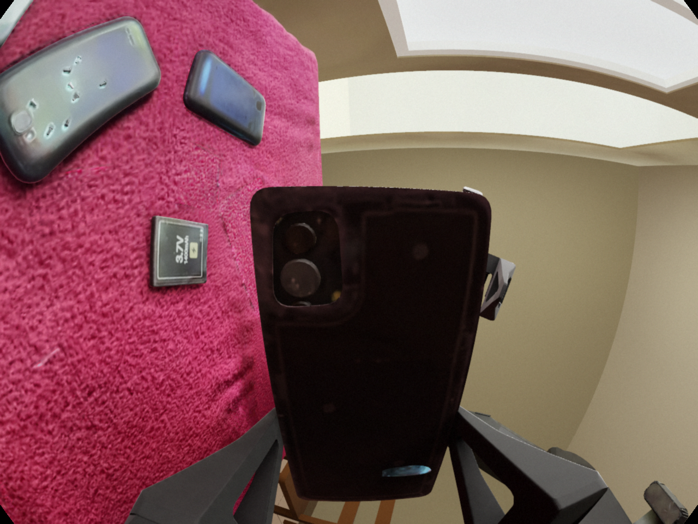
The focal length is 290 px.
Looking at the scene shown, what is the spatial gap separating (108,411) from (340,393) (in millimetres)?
151

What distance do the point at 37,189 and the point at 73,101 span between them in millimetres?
48

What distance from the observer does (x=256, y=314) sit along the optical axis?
29.1 cm

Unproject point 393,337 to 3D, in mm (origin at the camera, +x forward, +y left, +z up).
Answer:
(94, -15, -25)

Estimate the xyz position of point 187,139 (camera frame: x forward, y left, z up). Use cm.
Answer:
(18.5, 12.2, 9.3)

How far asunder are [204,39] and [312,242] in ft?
0.760

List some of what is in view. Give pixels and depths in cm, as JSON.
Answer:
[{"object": "dark grey phone battery", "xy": [176, 248], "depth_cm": 18.0}, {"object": "dark phone back cover", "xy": [341, 356], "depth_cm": 9.6}]

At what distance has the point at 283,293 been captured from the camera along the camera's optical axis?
0.093m

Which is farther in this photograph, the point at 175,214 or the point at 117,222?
the point at 175,214

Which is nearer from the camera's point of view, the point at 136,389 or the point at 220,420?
the point at 136,389

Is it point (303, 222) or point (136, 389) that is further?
point (136, 389)

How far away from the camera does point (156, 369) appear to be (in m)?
0.164

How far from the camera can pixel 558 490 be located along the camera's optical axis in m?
0.043

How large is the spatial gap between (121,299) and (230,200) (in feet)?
0.439

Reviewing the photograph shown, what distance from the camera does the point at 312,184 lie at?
1.394ft

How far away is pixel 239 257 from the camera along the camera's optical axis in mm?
261

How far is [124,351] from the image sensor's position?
140 millimetres

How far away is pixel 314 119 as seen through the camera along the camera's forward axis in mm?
418
